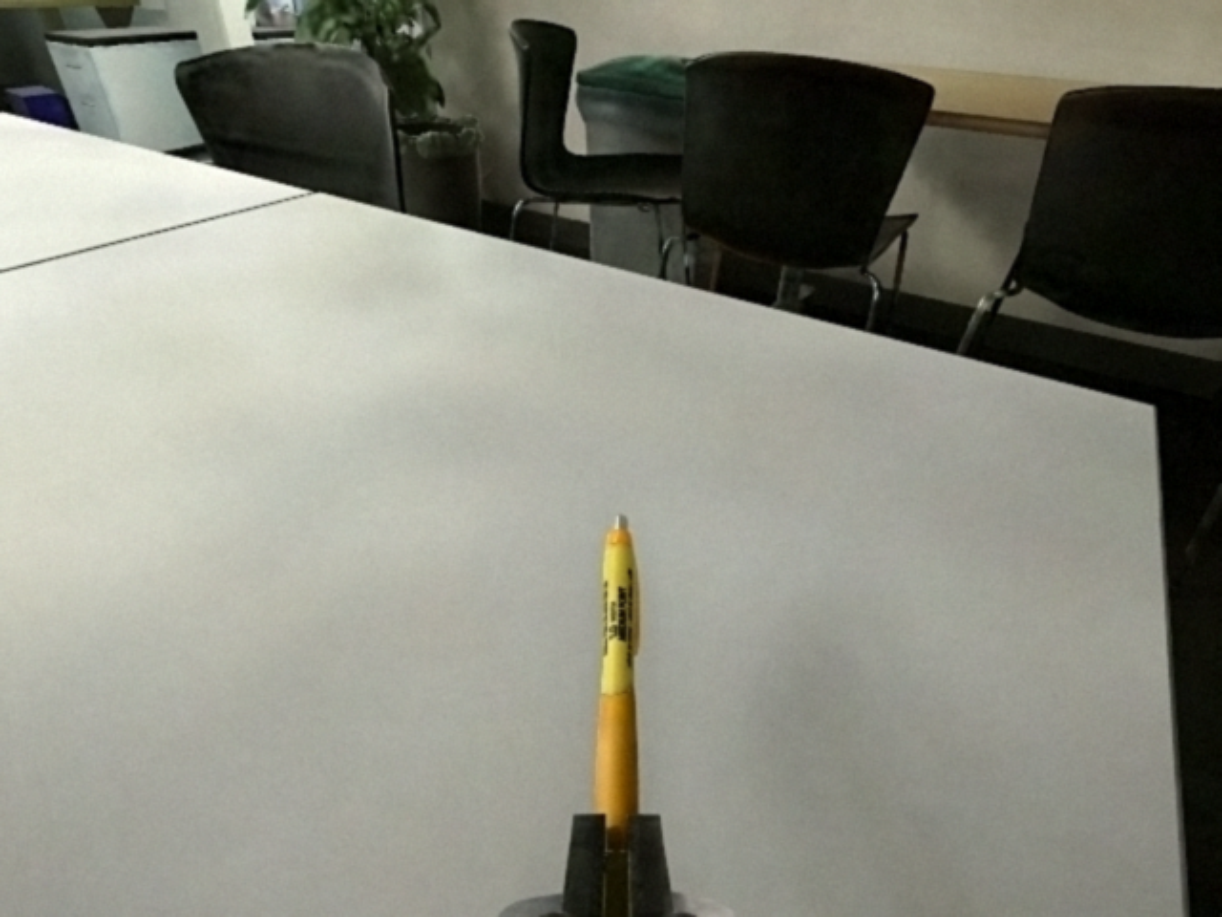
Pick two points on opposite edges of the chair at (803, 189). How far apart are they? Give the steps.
True size ≈ 41.4 cm
Endpoints: (683, 173), (890, 202)
Apparent size = √((890 - 683)² + (202 - 173)²) = 209 px
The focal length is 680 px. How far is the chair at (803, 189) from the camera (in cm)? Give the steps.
Distance from the camera = focal length · true size / apparent size = 680 · 41.4 / 209 = 134.7 cm
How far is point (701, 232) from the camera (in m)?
1.482
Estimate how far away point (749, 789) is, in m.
0.210
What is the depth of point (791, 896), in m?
0.186
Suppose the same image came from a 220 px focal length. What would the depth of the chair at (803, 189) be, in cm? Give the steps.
Distance from the camera = focal length · true size / apparent size = 220 · 41.4 / 209 = 43.6 cm
